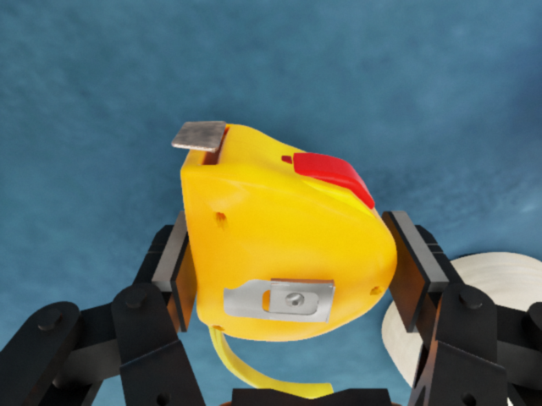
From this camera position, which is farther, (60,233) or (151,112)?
(60,233)

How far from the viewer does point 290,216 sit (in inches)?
3.48

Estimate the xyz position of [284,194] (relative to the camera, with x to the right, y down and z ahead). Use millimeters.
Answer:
(3, -2, 86)

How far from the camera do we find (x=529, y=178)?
0.172m

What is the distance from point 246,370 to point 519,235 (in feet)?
0.554

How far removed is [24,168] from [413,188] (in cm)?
19.7

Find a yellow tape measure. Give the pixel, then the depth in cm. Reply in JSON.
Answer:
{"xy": [261, 250], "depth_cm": 9.2}

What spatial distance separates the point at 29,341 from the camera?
0.073 metres

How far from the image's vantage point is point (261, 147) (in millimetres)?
96

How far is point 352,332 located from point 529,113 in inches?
6.47

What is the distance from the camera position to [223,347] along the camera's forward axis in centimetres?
13.9

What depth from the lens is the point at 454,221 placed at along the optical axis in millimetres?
184

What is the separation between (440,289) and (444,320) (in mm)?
15

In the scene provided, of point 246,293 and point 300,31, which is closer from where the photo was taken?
point 246,293

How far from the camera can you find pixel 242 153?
0.291 feet

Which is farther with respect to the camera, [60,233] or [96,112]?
[60,233]

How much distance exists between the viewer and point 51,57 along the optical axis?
139 millimetres

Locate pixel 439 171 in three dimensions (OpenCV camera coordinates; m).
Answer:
(0.086, -0.016, 0.169)
